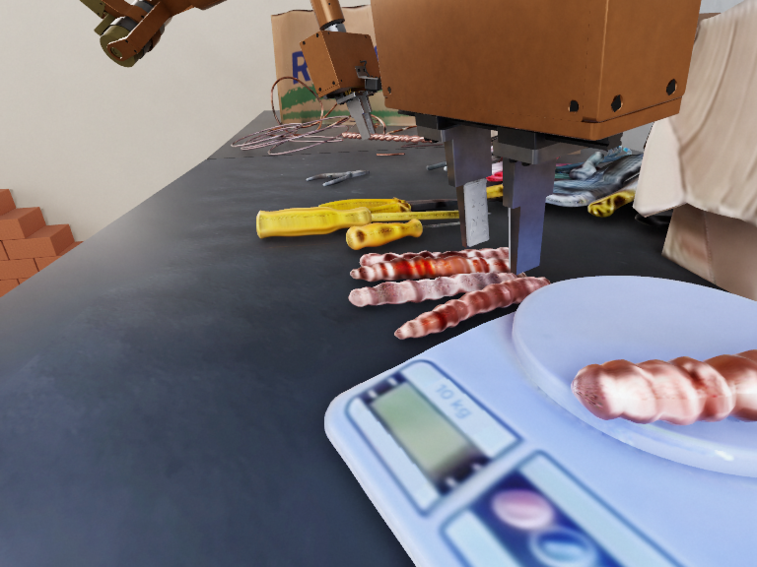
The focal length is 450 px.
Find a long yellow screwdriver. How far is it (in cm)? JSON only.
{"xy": [312, 224], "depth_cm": 43.3}
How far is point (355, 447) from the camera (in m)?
0.180
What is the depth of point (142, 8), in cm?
78.4
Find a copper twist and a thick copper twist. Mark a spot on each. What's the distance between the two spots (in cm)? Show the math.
Copper twist: pixel (524, 284), depth ≈ 30.7 cm
Thick copper twist: pixel (609, 386), depth ≈ 14.4 cm
Gap in the image plane ≈ 4.1 cm
Depth gap = 30.7 − 14.4 = 16.3 cm
Straight-line distance = √(gap in the image plane² + depth gap²) = √(4.1² + 16.3²) = 16.8 cm
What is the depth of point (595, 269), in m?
0.362
